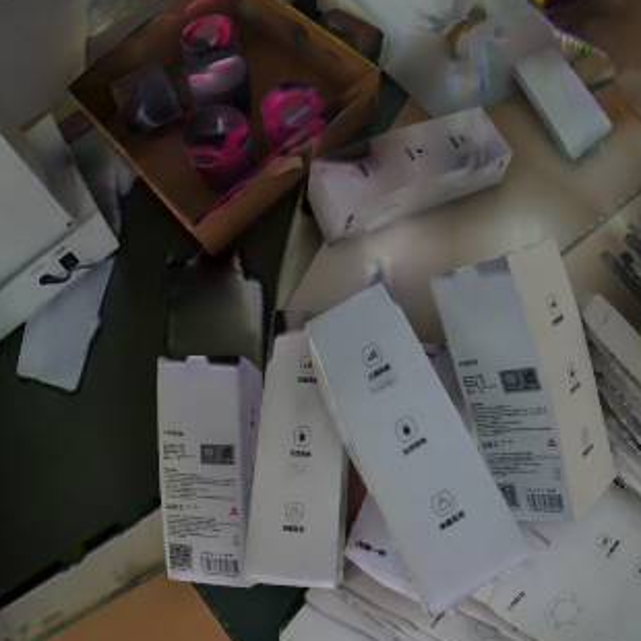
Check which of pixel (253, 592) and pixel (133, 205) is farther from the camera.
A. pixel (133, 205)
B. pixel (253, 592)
A. pixel (133, 205)
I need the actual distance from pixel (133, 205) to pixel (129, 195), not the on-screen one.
0.6 in
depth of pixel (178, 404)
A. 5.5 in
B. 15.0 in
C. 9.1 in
B. 15.0 in
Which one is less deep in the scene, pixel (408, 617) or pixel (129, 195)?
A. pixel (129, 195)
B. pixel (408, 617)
B. pixel (408, 617)
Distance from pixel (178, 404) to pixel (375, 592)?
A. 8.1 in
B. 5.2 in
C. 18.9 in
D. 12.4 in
A. 8.1 in
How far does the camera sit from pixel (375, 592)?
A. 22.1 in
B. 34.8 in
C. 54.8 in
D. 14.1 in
D. 14.1 in
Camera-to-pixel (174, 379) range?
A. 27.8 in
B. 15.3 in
B. 15.3 in
